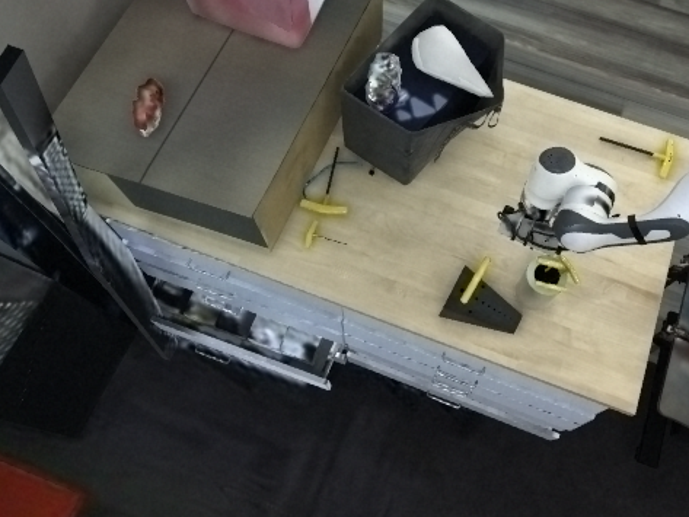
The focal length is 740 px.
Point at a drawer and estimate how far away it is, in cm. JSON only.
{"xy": [507, 389], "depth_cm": 208.6}
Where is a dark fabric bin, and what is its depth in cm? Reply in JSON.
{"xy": [357, 127], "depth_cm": 194.2}
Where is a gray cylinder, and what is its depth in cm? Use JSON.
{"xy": [530, 297], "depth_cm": 185.7}
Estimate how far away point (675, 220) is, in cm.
134.6
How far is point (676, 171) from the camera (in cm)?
211.4
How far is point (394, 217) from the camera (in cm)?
203.2
